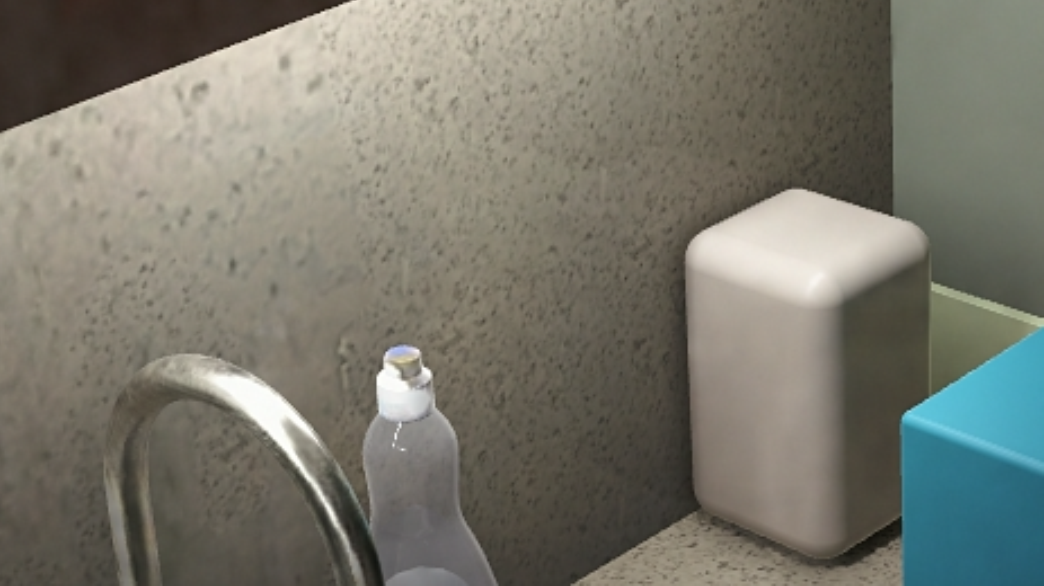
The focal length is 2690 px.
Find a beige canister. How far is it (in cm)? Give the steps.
Location: (788, 438)
Edges: (808, 192), (808, 556)
Size in the image = 556 - 192 = 364 px
Real size ≈ 24.3 cm
Depth = focal length · real size / size in the image = 2690 · 24.3 / 364 = 179.6 cm
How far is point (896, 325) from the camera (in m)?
1.76
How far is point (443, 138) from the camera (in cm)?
160.7
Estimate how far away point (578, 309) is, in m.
1.73
